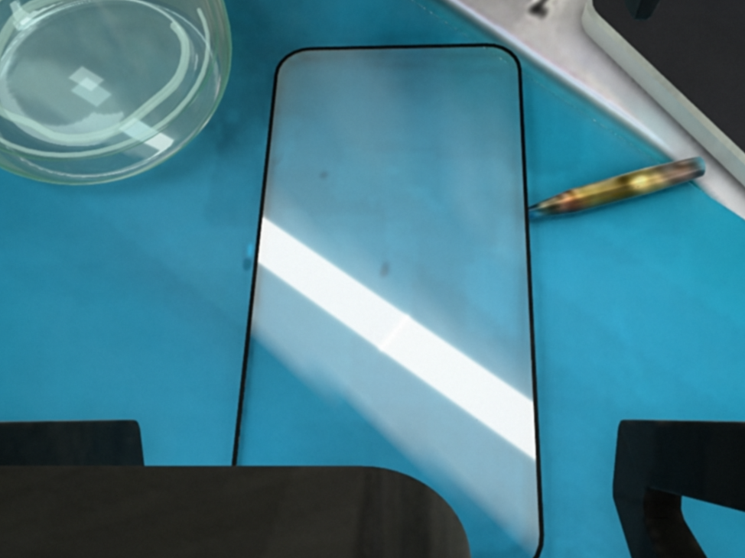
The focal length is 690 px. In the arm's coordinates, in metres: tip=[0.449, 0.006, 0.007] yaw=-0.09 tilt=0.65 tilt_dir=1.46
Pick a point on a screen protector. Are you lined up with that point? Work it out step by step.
Screen protector: pixel (404, 353)
Where the gripper would land, going straight down: (384, 494)
Error right in the picture ≈ 0.004 m
Error up in the picture ≈ 0.033 m
Picture right, in the arm's axes = (cos(yaw), sin(yaw)) = (cos(-0.09), sin(-0.09)) = (0.996, -0.090)
Picture up, in the arm's axes = (-sin(yaw), cos(yaw)) = (0.090, 0.996)
Move = error right × picture right + error up × picture up = 0.004 × (0.996, -0.090) + 0.033 × (0.090, 0.996) = (0.007, 0.033) m
New position = tip + move = (0.449, 0.006) + (0.007, 0.033) = (0.456, 0.039) m
Distance to move = √(0.007² + 0.033²) = 0.034 m
Lined up (within 0.02 m)? 0.034 ≥ 0.02, so no
